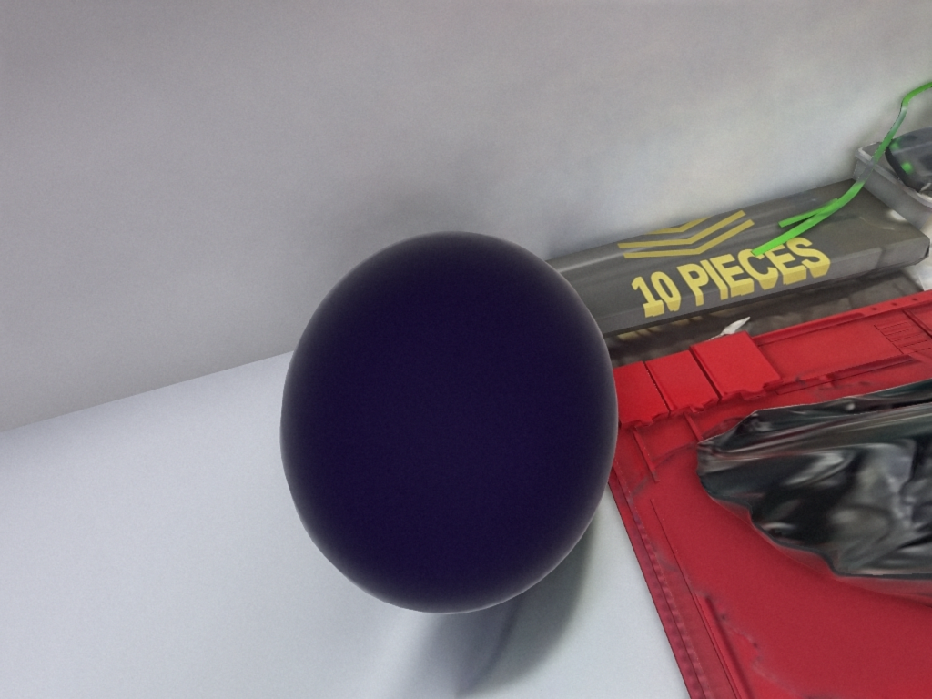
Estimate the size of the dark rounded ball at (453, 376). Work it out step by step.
Physical size: about 22.6 cm
Endpoints: (432, 613), (466, 232)
Size in pixels = sqrt((466 - 432)^2 + (613 - 232)^2) = 383 px
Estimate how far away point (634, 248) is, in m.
0.48
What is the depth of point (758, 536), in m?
0.32
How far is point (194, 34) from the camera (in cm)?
30.4
